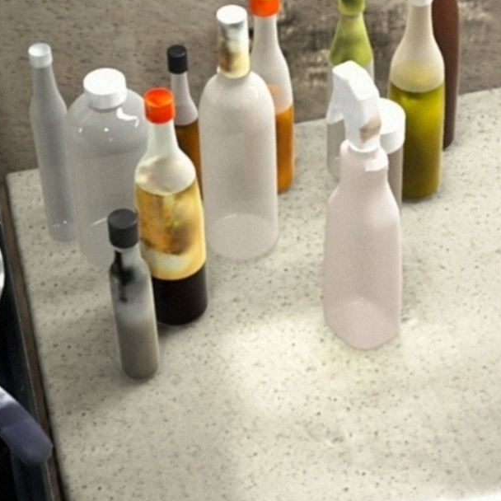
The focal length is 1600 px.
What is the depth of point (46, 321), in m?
1.579
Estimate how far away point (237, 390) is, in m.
1.484
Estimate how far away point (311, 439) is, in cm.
143.1
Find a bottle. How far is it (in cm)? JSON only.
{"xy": [170, 193], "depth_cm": 144.7}
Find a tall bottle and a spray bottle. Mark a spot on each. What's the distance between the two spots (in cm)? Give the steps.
Tall bottle: at (241, 105), depth ≈ 149.4 cm
Spray bottle: at (369, 241), depth ≈ 141.3 cm
Offset across the image ≈ 15.9 cm
Depth offset = 149.4 - 141.3 = 8.1 cm
Straight-line distance = sqrt(offset across the image^2 + depth offset^2) = sqrt(15.9^2 + 8.1^2) = 17.8 cm
